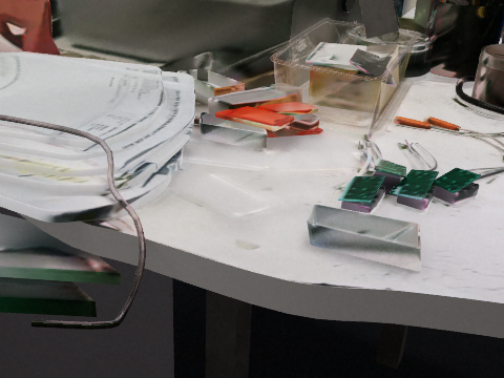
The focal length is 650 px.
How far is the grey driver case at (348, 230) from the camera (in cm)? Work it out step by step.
True size ~ 7.5 cm
Edge pixels: (306, 221), (420, 247)
Size in pixels = sqrt((420 - 306)**2 + (247 - 221)**2) = 117 px
Distance = focal length * true size / size in pixels = 650 * 7.5 / 117 = 41.7 cm
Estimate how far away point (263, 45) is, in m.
0.673
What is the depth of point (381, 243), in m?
0.406
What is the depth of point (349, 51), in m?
0.665
